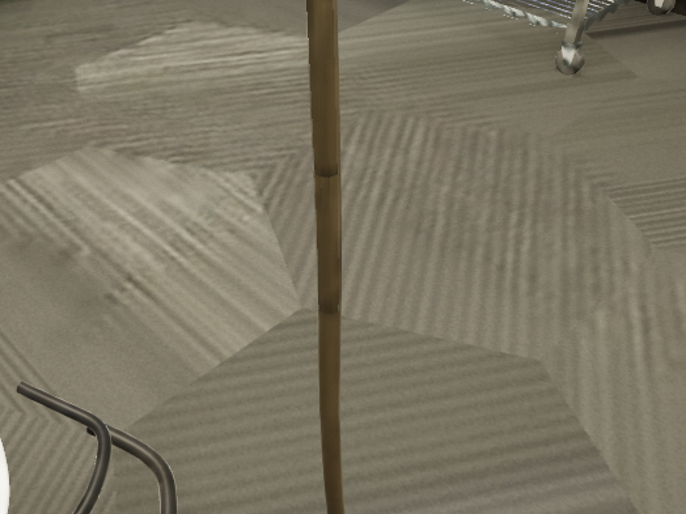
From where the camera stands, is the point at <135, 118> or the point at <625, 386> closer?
point at <625, 386>
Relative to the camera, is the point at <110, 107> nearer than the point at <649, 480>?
no
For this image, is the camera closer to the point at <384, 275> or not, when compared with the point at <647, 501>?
no
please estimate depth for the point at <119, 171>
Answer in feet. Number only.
4.7
